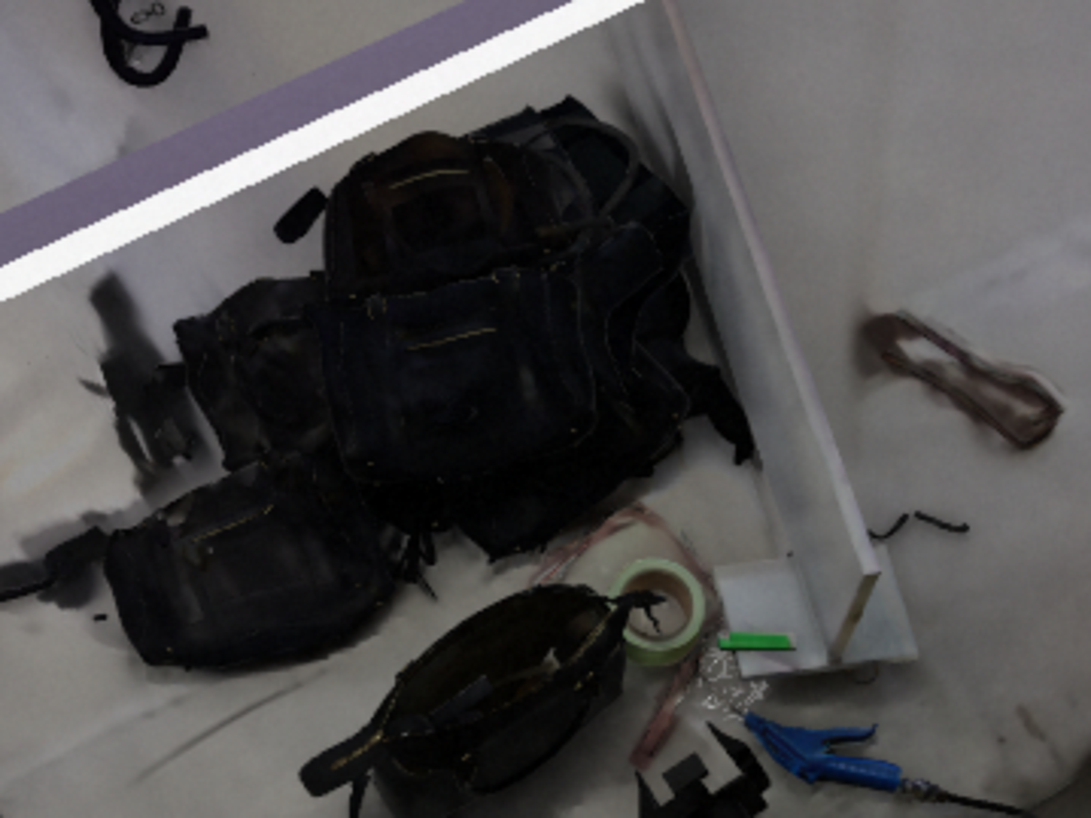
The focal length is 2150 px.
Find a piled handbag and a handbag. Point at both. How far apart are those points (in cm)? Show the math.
Piled handbag: at (290, 399), depth: about 255.0 cm
Handbag: at (250, 594), depth: about 251.1 cm
Difference across the image: about 22.7 cm
Depth difference = 255.0 - 251.1 = 3.9 cm
Straight-line distance = sqrt(difference across the image^2 + depth difference^2) = sqrt(22.7^2 + 3.9^2) = 23.0 cm
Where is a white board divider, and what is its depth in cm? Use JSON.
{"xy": [782, 415], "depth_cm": 242.0}
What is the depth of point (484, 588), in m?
2.55
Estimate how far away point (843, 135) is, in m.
2.90
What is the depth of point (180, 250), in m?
2.83
